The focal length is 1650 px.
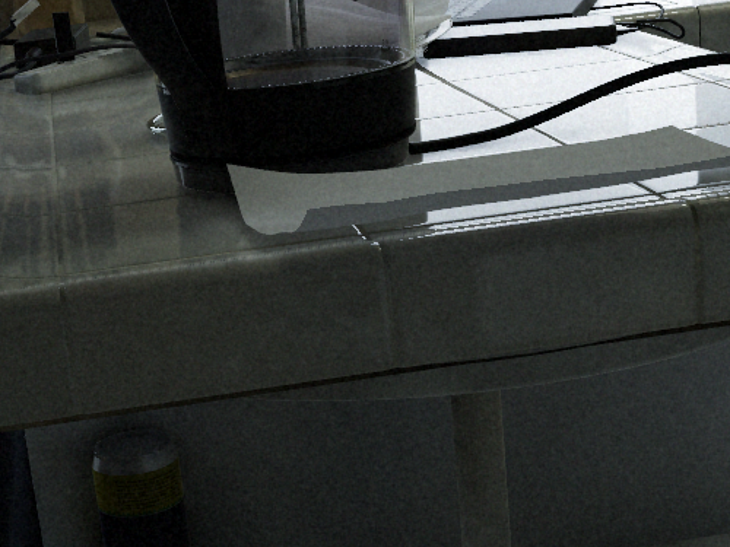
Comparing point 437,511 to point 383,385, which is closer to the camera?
point 383,385

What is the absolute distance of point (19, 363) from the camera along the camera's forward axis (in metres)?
0.77

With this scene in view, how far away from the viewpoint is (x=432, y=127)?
1117mm

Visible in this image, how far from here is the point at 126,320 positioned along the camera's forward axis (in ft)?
2.54

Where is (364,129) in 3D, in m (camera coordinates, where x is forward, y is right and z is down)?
(0.951, -0.001, -0.082)

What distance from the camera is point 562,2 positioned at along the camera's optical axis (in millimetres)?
1572

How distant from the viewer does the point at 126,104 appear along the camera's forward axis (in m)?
1.36

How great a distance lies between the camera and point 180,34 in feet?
3.06

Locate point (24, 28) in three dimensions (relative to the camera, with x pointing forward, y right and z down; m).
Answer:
(1.905, -0.393, -0.282)

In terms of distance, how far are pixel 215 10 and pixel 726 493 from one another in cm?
53.3

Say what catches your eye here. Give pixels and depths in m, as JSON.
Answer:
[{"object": "kettle stand cable", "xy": [495, 133], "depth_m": 1.041}, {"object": "white paper sheet", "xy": [590, 164], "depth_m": 0.943}]

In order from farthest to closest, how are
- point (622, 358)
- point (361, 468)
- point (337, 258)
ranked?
point (361, 468) > point (622, 358) > point (337, 258)

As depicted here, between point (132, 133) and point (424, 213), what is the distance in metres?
0.40

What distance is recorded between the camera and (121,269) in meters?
0.82

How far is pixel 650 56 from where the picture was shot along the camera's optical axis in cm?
133.4

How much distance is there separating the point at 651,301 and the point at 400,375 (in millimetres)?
129

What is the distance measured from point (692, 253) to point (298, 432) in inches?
15.25

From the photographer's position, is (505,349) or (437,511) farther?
(437,511)
